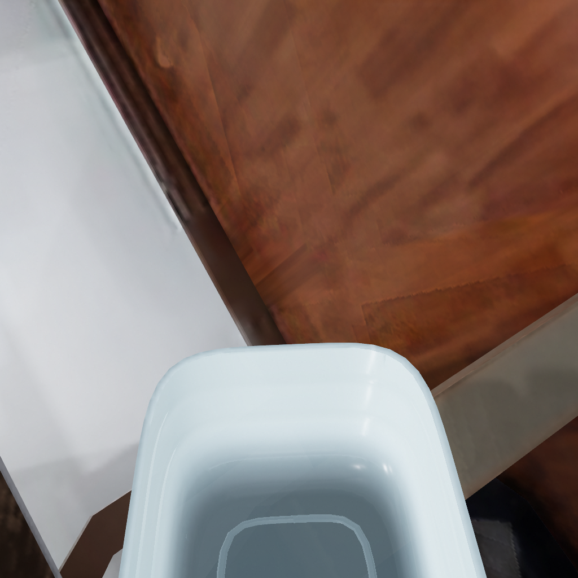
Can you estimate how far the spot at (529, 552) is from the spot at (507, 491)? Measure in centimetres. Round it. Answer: 10 centimetres
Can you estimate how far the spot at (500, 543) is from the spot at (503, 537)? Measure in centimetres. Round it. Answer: 2 centimetres
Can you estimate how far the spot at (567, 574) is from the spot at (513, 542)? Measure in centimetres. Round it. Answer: 9 centimetres
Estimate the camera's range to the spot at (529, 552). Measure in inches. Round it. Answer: 44 inches
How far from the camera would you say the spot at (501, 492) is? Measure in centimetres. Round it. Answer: 115 centimetres
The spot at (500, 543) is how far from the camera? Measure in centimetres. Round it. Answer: 119 centimetres
